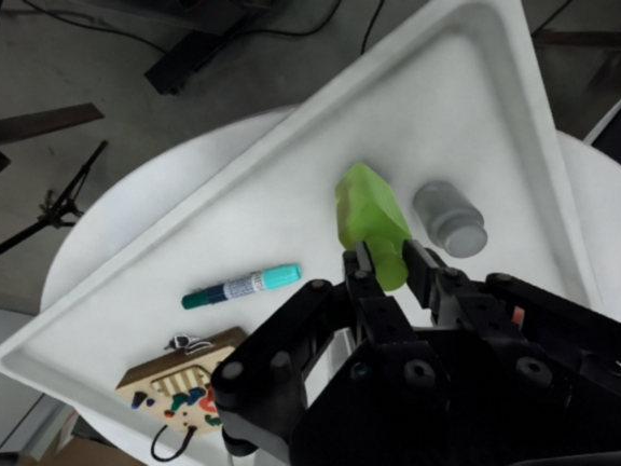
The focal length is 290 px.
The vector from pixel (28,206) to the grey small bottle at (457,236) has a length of 149.2 centimeters.
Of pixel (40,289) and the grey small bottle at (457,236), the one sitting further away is pixel (40,289).
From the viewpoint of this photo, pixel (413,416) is 6.0 centimeters away.
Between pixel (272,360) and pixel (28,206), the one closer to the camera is pixel (272,360).
